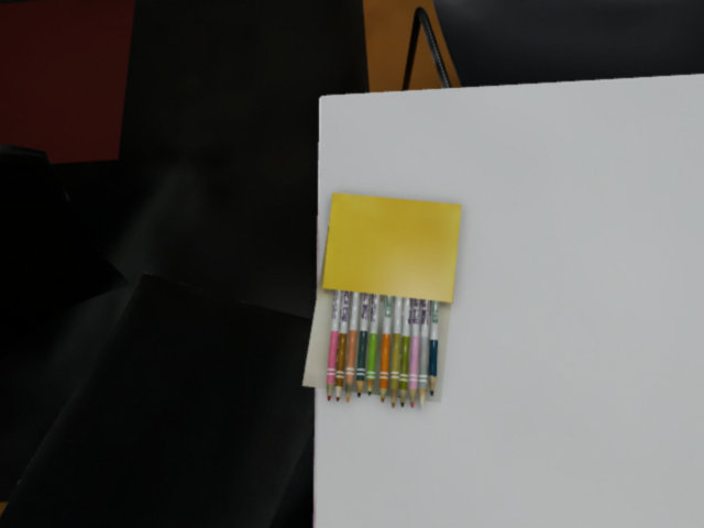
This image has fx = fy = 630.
The distance between the lens and the light grey pencil at <422, 334> is five hundred fifty millimetres.
The z-distance from the camera to the pink pencil at <413, 397> is five hundred thirty-four millimetres.
Relative to the camera, the olive pencil at <407, 308> sits at a depth of five hundred fifty-eight millimetres.
The distance from the camera to the spot at <572, 509> is five hundred three millimetres.
